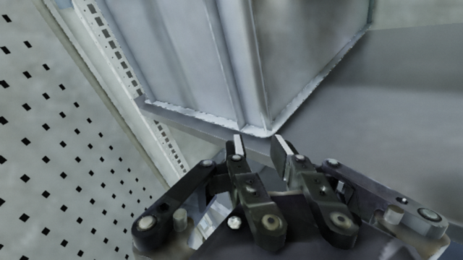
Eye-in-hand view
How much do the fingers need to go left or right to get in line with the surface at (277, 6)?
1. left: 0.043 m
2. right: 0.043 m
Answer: 2
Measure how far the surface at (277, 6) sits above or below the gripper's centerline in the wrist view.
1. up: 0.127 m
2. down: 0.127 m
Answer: 1
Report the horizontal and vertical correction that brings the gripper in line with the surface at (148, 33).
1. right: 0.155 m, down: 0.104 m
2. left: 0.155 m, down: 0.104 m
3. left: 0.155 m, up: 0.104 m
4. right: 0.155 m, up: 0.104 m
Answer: 3
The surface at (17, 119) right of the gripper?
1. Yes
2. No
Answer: 2
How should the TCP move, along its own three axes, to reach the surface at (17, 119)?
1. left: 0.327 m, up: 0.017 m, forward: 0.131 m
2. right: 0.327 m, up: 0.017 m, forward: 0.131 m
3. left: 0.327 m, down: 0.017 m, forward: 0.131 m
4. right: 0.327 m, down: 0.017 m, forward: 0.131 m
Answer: 3
